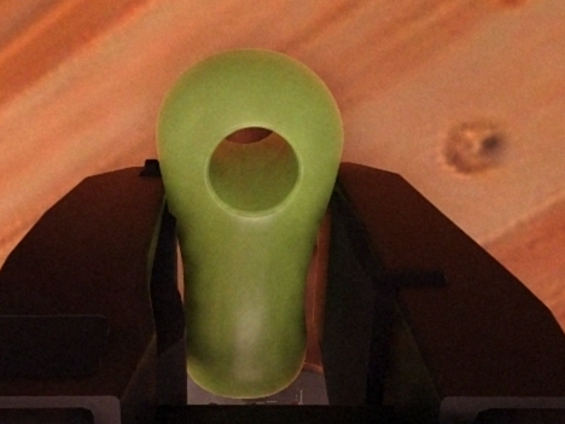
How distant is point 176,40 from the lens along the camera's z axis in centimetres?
11.4

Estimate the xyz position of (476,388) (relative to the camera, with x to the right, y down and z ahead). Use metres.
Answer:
(0.014, 0.013, 0.064)

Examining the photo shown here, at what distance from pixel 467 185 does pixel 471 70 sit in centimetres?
1.8

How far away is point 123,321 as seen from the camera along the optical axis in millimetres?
72

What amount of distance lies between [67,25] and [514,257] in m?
0.077

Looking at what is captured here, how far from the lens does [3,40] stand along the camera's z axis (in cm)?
11.3

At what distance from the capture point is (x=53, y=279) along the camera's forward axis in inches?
2.99

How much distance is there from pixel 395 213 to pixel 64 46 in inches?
2.13

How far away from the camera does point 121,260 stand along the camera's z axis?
3.13 inches

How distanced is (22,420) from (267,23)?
0.070 metres

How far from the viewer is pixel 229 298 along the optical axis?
98 mm

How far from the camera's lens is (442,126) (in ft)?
0.402

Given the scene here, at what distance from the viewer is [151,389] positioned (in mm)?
72

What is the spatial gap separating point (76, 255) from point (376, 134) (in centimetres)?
5.7

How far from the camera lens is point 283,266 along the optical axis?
3.80 inches

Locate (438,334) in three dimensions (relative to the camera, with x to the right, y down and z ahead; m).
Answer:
(0.013, 0.010, 0.070)

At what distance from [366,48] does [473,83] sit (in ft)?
0.054

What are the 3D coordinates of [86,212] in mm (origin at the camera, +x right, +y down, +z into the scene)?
(-22, 0, 90)
